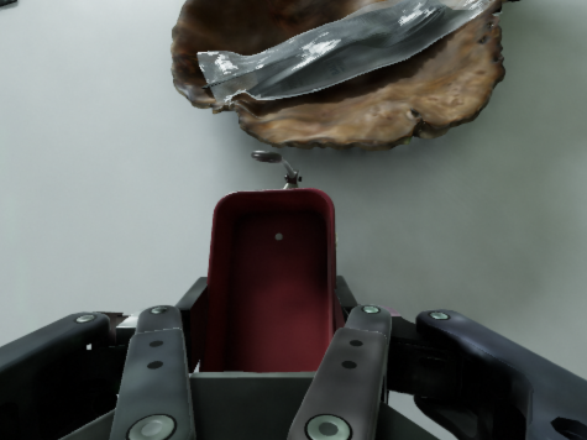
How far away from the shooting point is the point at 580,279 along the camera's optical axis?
230mm

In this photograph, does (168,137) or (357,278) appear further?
(168,137)

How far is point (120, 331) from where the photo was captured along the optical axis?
0.345 ft

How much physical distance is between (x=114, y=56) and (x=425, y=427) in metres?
0.383

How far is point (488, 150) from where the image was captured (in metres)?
0.264

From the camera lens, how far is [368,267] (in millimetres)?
245

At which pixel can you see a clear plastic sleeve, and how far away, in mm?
(341, 42), 254 mm

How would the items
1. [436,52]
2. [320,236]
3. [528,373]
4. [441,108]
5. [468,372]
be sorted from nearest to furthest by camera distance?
[528,373], [468,372], [320,236], [441,108], [436,52]

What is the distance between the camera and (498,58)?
0.227 metres

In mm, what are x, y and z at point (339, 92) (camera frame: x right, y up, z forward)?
(34, 96, 268)

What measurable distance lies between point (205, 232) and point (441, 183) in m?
0.175

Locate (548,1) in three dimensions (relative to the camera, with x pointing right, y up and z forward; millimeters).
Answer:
(212, 182, 301)

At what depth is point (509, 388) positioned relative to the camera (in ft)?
0.246

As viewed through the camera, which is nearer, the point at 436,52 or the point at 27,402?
the point at 27,402

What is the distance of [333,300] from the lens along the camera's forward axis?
130 mm

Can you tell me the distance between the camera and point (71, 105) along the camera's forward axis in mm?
315

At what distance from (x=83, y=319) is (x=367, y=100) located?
0.705ft

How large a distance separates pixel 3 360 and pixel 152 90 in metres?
0.281
